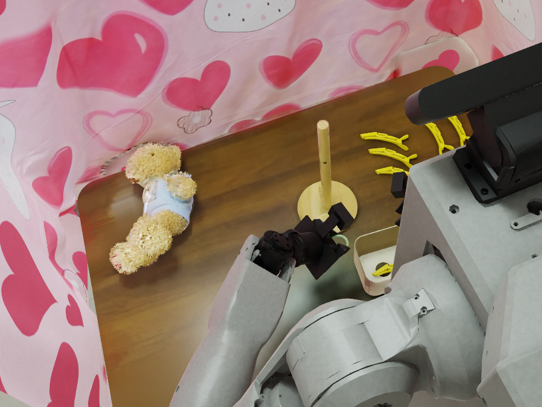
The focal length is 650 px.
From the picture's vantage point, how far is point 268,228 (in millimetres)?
1466

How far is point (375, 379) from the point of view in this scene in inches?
24.61

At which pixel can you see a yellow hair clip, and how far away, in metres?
[381,136], 1.531 metres

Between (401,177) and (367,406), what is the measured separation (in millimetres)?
631

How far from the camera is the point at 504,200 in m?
0.63

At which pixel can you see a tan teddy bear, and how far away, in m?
(156,171), 1.464 m

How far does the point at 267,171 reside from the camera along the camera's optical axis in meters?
1.53

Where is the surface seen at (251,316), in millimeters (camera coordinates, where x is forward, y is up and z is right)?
(1026, -176, -31)

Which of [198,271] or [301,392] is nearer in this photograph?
[301,392]

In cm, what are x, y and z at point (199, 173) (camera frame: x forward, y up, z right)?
(155.0, 7.0, -16.9)

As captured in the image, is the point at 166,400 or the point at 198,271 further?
the point at 198,271

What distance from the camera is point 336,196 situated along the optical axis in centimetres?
147.4

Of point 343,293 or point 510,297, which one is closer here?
point 510,297

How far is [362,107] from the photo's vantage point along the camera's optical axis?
1.59m

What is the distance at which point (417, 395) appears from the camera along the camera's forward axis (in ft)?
3.53

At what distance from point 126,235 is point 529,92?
108.6 cm

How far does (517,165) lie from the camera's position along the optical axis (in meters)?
0.58

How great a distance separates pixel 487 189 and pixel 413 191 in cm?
7.5

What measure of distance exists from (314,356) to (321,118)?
39.34 inches
